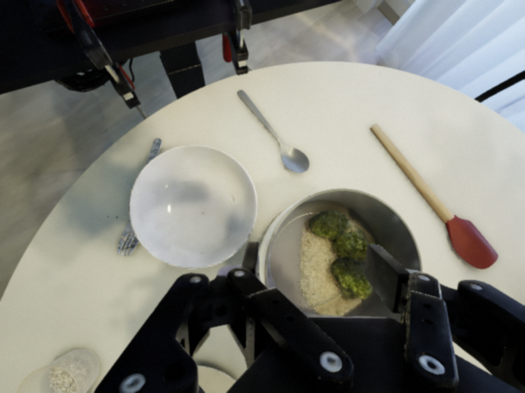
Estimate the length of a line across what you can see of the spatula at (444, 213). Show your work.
True size ~ 31.8 cm
Edges: (372, 126), (488, 266)
Apparent size = sqrt((488 - 372)**2 + (266 - 126)**2) = 182 px
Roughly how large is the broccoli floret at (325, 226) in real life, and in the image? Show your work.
True size ~ 5.5 cm
Edges: (314, 234), (343, 214)
Apparent size = sqrt((343 - 314)**2 + (234 - 214)**2) = 35 px
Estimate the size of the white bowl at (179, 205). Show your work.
True size ~ 18.0 cm
Edges: (128, 207), (257, 207)
Apparent size = 257 - 128 = 129 px
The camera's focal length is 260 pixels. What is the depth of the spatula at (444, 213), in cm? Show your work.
Depth = focal length * true size / apparent size = 260 * 31.8 / 182 = 45.4 cm
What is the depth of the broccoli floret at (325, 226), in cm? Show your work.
Depth = focal length * true size / apparent size = 260 * 5.5 / 35 = 40.9 cm
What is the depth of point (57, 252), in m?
0.385
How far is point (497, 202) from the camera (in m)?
0.483
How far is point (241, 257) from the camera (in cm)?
41.5
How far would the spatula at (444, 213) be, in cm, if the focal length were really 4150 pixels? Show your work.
Depth = focal length * true size / apparent size = 4150 * 31.8 / 182 = 725.1 cm
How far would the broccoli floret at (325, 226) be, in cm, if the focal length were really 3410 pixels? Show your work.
Depth = focal length * true size / apparent size = 3410 * 5.5 / 35 = 535.9 cm
